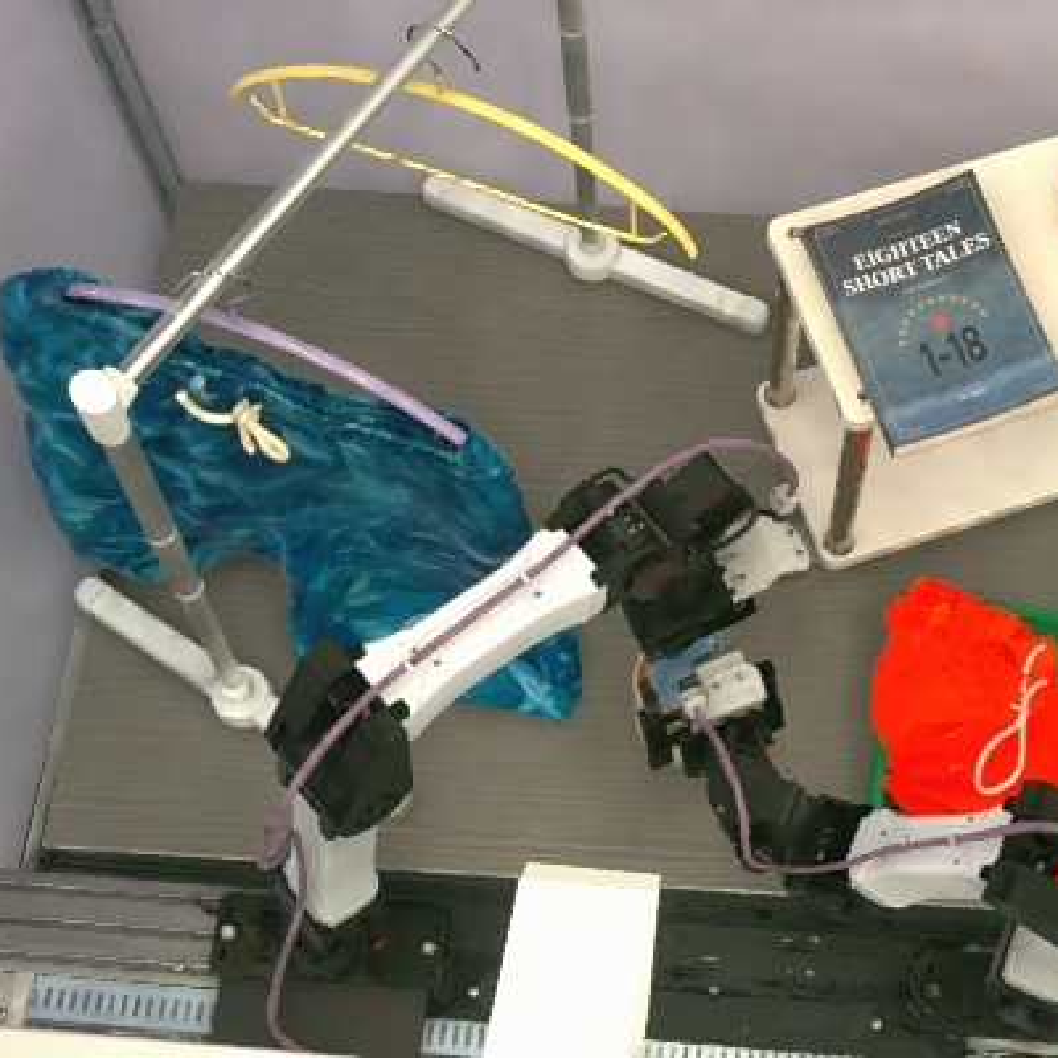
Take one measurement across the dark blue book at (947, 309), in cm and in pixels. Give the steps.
Real size ≈ 15.0 cm
Opposite edges: (847, 351), (1020, 279)
Apparent size = √((1020 - 847)² + (351 - 279)²) = 187 px
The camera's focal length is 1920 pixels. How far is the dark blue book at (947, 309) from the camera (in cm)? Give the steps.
Depth = focal length · real size / apparent size = 1920 · 15.0 / 187 = 154.0 cm
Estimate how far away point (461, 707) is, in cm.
177.9
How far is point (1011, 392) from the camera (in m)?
1.496
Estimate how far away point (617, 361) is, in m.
1.928
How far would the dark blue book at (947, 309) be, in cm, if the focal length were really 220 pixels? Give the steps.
Depth = focal length · real size / apparent size = 220 · 15.0 / 187 = 17.6 cm
